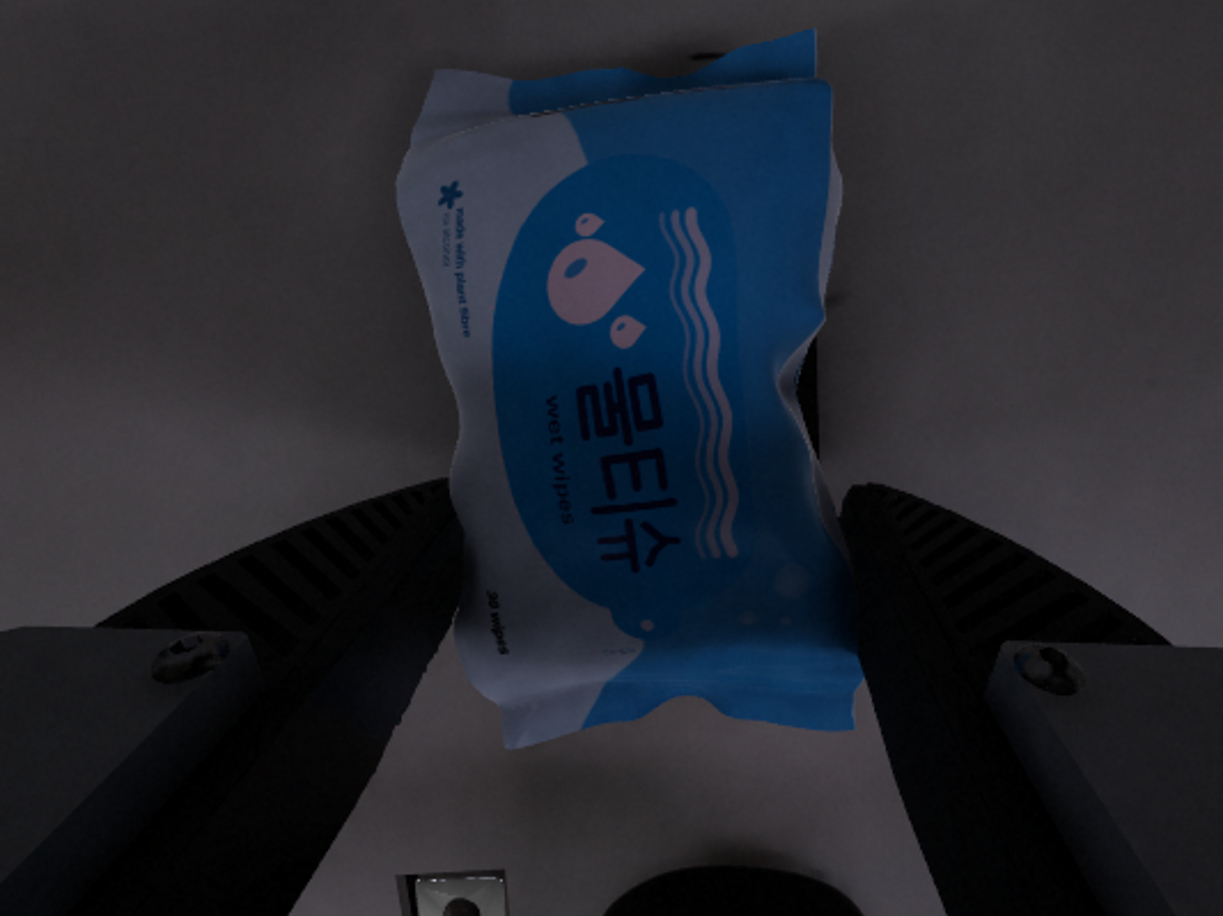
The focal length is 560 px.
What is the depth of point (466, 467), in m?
0.101
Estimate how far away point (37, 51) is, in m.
0.151
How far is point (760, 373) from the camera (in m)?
0.091
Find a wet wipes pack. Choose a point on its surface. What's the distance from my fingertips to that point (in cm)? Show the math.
Where the fingertips would meet: at (659, 521), depth ~ 12.9 cm
Wet wipes pack: at (668, 513), depth ~ 9.0 cm
Ahead = object depth - fingertip depth = 9.0 - 12.9 = -3.9 cm
Right of the fingertips ~ 0.4 cm
Down from the fingertips ~ -0.6 cm
Straight-line distance = sqrt(ahead**2 + right**2 + down**2) = sqrt((-3.9)**2 + 0.4**2 + (-0.6)**2) = 4.0 cm
